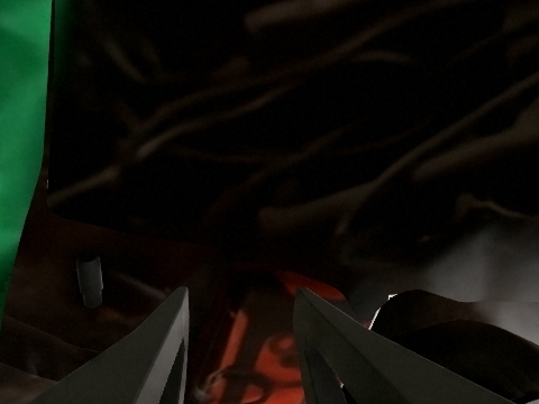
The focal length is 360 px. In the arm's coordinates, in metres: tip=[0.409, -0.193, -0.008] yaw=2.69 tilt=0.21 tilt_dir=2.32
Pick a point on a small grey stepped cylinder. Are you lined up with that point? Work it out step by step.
Small grey stepped cylinder: pixel (89, 260)
Going straight down, the gripper lands at: (220, 244)
Gap right in the image ≈ -0.060 m
Gap up in the image ≈ -0.036 m
Image right, in the arm's axes = (cos(yaw), sin(yaw)) = (cos(2.69), sin(2.69)) = (-0.900, 0.436)
Image up, in the arm's axes = (-sin(yaw), cos(yaw)) = (-0.436, -0.900)
Move = gap right * image right + gap up * image up = -0.060 * (-0.900, 0.436) + (-0.036) * (-0.436, -0.900) = (0.070, 0.006) m
New position = tip + move = (0.409, -0.193) + (0.070, 0.006) = (0.479, -0.187) m
Length of the move = sqrt(0.070^2 + 0.006^2) = 0.070 m
Lined up (within 0.02 m)? 0.070 >= 0.02, so no
